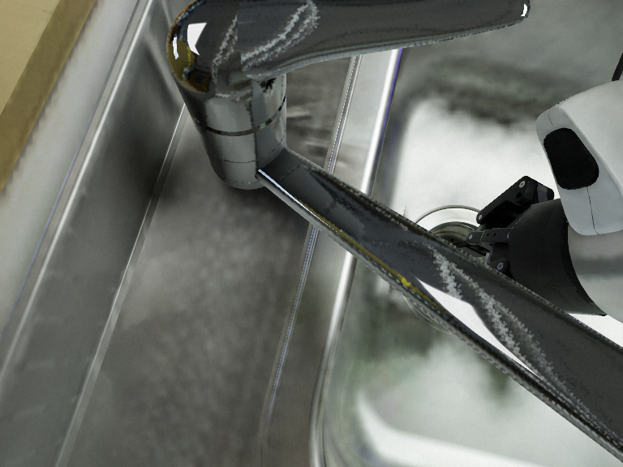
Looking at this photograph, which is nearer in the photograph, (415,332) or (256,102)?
(256,102)

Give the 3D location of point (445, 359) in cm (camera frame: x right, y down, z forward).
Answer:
(11.8, 11.1, 36.4)

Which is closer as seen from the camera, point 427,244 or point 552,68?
point 427,244

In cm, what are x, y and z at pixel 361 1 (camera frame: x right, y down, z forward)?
(1.7, -7.9, 14.1)

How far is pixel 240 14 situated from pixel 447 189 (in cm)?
30.4

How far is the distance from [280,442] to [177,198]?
140 millimetres

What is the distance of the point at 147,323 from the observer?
0.711 ft

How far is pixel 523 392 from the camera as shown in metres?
0.360

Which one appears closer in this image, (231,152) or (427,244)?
(427,244)

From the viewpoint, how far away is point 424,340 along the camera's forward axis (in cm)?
36.8

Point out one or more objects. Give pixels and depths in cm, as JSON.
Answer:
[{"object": "tap", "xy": [233, 102], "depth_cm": 14.6}, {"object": "chrome faucet spout", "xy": [447, 277], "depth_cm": 14.7}]

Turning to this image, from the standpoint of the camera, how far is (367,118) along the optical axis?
0.803ft

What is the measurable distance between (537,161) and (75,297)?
0.410 m

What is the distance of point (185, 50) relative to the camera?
13.9cm

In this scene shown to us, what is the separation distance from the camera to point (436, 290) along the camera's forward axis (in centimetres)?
14.5

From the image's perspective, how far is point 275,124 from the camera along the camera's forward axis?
179 mm

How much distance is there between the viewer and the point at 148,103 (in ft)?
0.665
